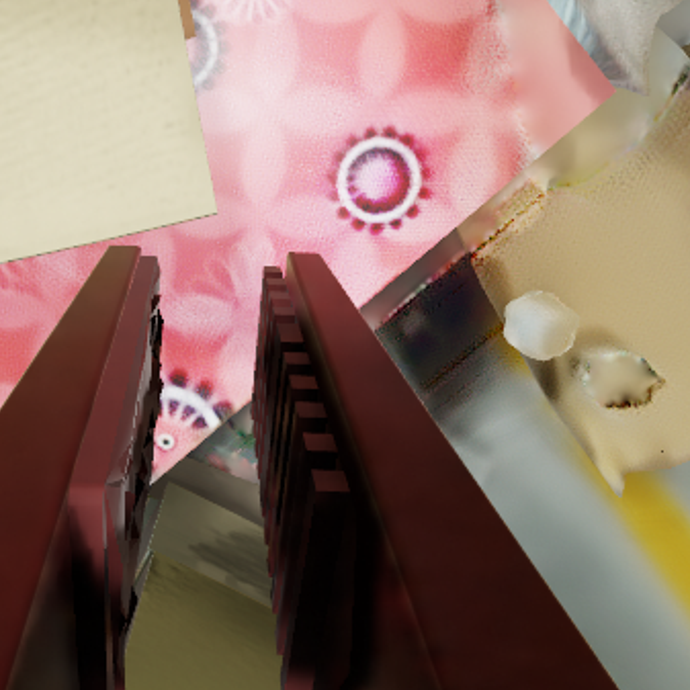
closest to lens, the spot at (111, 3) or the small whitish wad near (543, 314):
spot at (111, 3)
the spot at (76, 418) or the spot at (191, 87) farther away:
spot at (191, 87)
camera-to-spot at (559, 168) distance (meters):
0.52
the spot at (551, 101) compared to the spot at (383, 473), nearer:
spot at (383, 473)
